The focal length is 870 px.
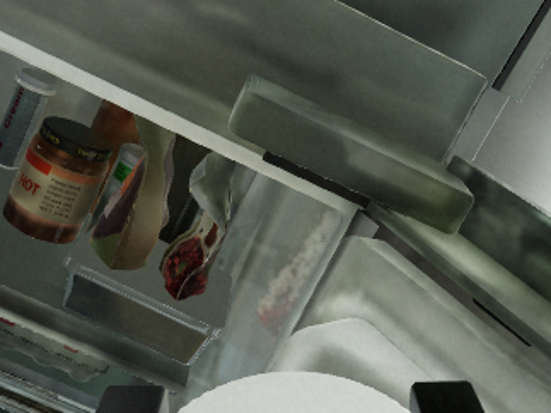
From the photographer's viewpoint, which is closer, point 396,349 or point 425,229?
point 396,349

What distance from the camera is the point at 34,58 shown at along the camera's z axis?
48.6 cm

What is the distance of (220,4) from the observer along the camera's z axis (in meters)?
0.48

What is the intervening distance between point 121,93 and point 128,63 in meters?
0.02

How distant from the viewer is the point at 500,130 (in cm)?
94.4

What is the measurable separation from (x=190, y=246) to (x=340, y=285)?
1.223 feet

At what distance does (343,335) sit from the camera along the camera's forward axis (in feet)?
1.31

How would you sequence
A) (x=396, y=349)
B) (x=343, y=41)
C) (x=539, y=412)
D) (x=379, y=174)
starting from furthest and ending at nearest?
(x=343, y=41) → (x=379, y=174) → (x=396, y=349) → (x=539, y=412)

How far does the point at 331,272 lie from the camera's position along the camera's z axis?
0.44 m

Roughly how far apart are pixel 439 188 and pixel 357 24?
4.17 inches

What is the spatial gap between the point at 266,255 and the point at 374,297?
0.33m

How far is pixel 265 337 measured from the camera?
1.901 ft

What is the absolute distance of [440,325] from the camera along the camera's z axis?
1.273ft

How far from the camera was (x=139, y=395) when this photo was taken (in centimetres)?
9.9

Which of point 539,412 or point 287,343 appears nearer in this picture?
point 539,412

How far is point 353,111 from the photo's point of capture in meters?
0.49

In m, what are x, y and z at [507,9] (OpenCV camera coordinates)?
(0.139, -0.118, 0.518)

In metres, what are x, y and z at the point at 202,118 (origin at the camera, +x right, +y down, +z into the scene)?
(-0.042, -0.050, 0.495)

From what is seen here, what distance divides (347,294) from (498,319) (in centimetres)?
7.6

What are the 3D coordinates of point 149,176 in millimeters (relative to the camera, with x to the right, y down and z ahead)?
(-107, -25, 743)

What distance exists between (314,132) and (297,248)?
0.625ft

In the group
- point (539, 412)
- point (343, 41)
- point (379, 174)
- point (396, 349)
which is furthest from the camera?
point (343, 41)
